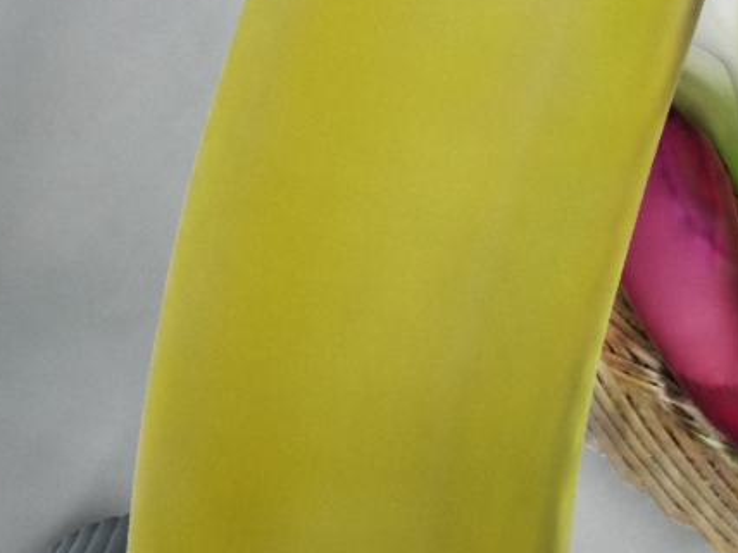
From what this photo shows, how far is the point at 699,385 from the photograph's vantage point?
30.0 cm

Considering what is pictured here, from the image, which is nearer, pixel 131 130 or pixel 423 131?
pixel 423 131

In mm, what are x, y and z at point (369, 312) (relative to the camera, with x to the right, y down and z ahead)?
(0, 2, 64)

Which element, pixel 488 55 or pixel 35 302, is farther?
pixel 35 302

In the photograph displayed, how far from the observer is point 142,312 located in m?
0.321

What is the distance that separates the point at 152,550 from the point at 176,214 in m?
0.256

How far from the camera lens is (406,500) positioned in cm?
6.3

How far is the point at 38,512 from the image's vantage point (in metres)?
0.323

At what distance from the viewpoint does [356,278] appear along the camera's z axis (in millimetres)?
65

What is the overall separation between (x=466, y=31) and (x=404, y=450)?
2.6cm

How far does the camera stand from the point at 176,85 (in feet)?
1.041

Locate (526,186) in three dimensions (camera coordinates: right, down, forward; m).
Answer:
(0.010, -0.006, 0.063)

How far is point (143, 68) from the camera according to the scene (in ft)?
1.036

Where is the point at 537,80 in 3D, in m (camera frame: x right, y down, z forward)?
(0.010, -0.012, 0.063)

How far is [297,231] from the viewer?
6.7 centimetres

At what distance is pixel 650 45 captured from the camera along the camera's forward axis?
0.224 ft

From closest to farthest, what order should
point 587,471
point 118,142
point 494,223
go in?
point 494,223, point 118,142, point 587,471

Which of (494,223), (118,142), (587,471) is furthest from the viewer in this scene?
(587,471)

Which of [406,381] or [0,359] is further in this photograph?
[0,359]

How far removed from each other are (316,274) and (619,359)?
0.254m
